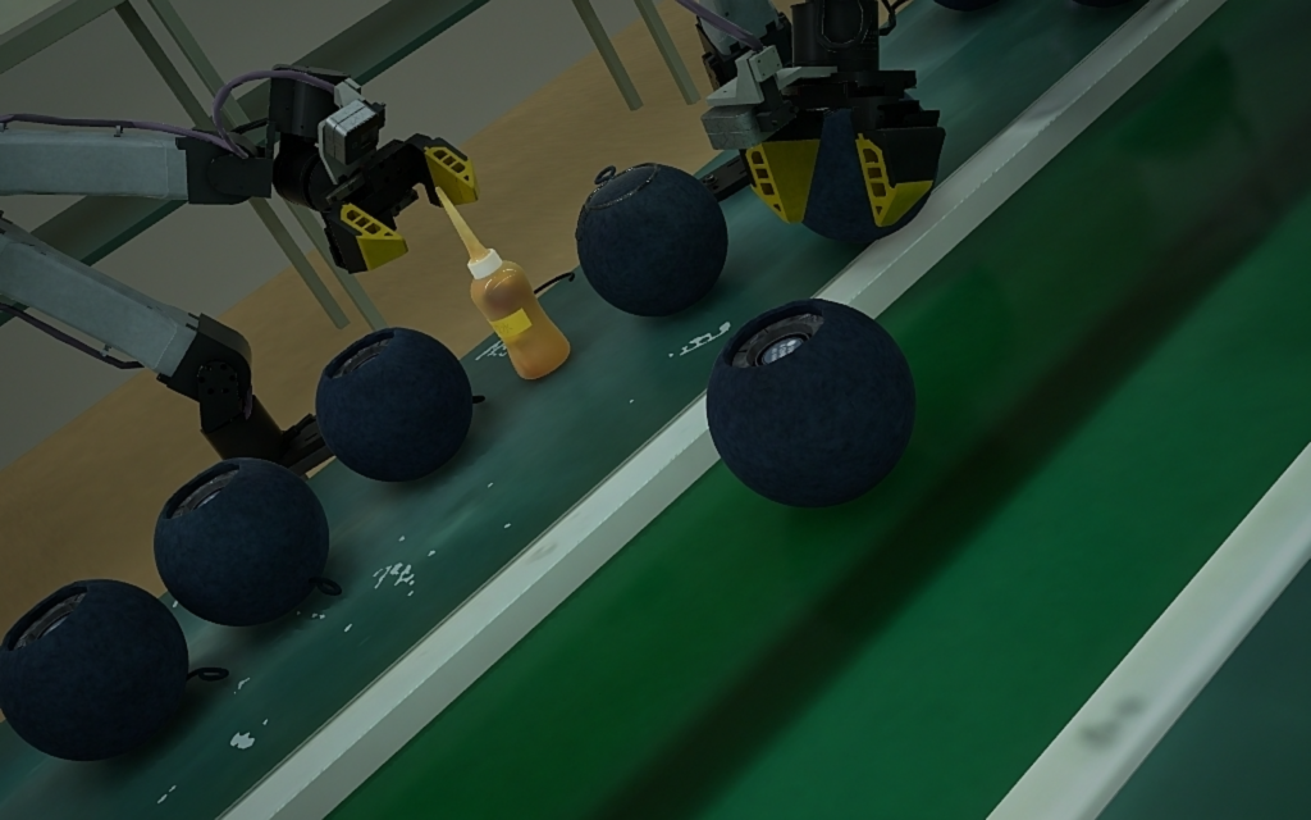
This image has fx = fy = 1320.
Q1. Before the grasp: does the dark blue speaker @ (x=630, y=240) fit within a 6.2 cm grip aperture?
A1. No

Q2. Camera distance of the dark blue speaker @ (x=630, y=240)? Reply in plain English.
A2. Its depth is about 108.4 cm.

